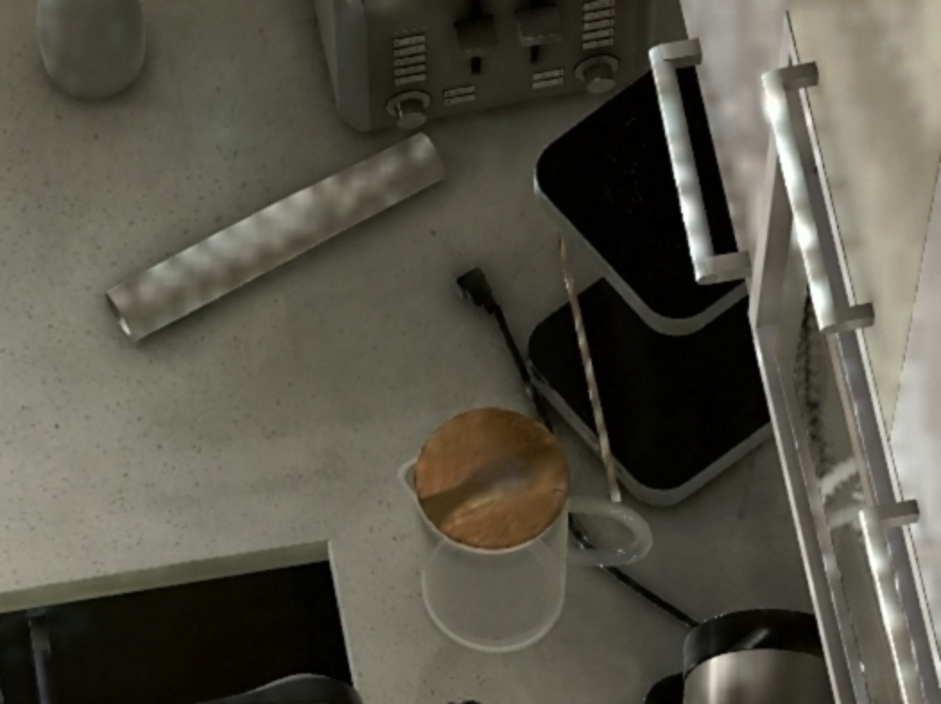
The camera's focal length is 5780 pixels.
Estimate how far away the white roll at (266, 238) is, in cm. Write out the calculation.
Real span ~ 28.2 cm
Endpoints: (116, 318), (435, 150)
Span in pixels = sqrt((435 - 116)**2 + (318 - 150)**2) = 361 px
Depth = focal length * real span / span in pixels = 5780 * 28.2 / 361 = 451.5 cm
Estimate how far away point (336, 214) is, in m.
4.480
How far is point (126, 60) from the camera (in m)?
4.531
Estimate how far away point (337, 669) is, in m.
4.694
